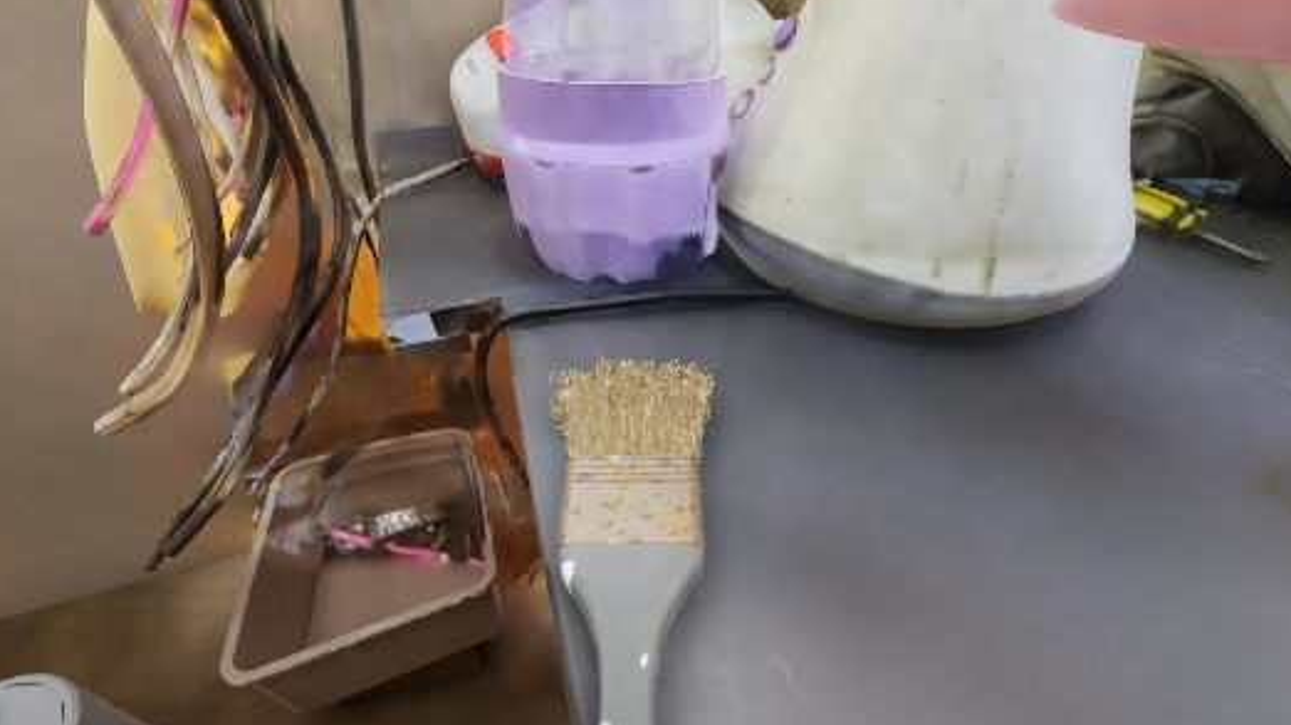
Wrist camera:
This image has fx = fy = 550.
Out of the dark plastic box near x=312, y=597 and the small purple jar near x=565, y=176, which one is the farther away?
the dark plastic box

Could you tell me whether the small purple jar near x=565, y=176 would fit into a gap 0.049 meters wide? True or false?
false

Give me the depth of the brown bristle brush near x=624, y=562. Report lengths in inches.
5.6 inches

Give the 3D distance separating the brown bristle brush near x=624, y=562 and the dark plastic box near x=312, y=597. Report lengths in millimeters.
532 millimeters

